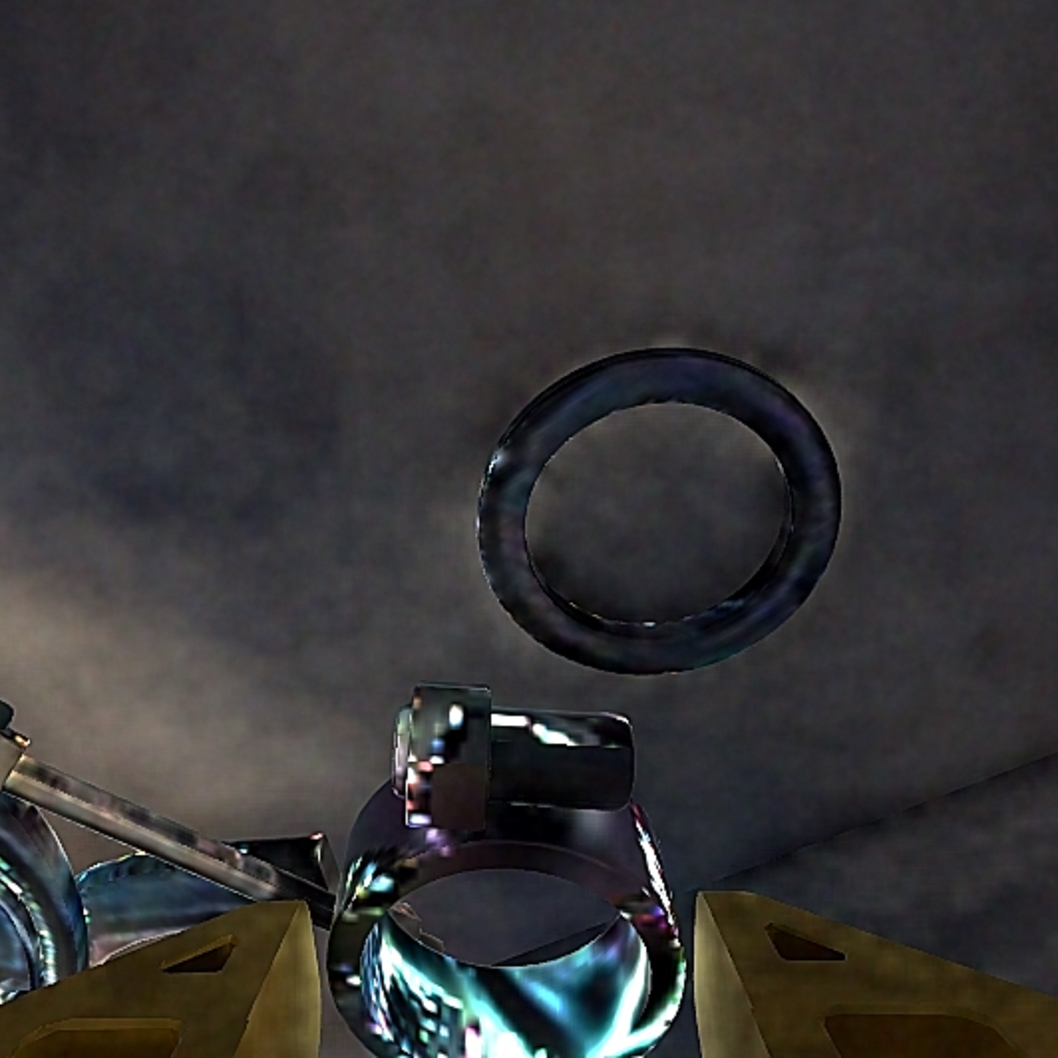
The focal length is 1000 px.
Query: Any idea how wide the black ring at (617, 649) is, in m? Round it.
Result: Best guess: 0.05 meters.
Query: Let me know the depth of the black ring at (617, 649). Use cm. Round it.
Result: 14 centimeters.
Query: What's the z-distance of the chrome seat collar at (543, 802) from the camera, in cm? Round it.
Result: Its depth is about 8 centimeters.
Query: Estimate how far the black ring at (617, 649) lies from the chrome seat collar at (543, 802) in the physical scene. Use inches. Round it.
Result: Best guess: 2 inches.
